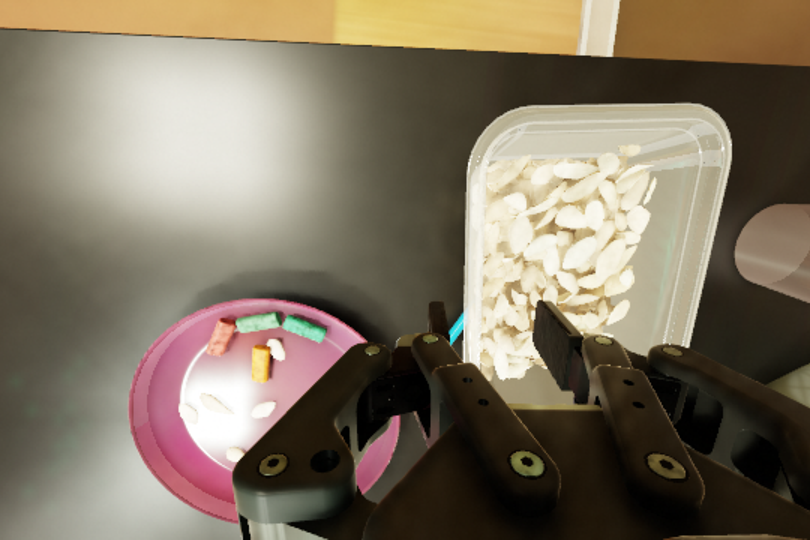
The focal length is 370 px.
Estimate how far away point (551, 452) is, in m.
0.080
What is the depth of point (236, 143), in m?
0.239
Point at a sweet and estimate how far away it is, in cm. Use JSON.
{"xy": [258, 353], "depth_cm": 26.3}
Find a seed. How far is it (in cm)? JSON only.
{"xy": [584, 246], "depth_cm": 22.7}
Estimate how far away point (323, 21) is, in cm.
83.4
